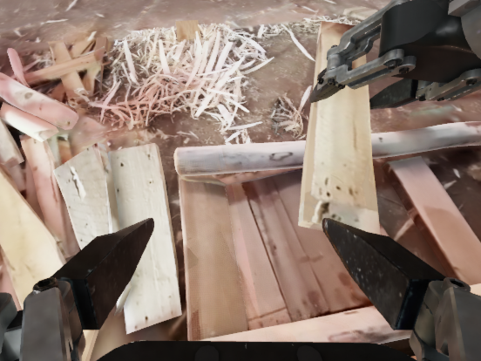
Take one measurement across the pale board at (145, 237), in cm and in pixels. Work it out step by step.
True size ≈ 24.3 cm
Edges: (136, 146), (154, 324)
Apparent size = sqrt((154 - 136)^2 + (324 - 146)^2) = 179 px
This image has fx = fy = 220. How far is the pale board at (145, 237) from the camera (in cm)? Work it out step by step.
Depth = focal length * true size / apparent size = 220 * 24.3 / 179 = 29.9 cm
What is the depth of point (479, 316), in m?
0.043
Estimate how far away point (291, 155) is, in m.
0.329
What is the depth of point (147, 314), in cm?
27.9
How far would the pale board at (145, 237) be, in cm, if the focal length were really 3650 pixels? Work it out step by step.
Depth = focal length * true size / apparent size = 3650 * 24.3 / 179 = 495.5 cm
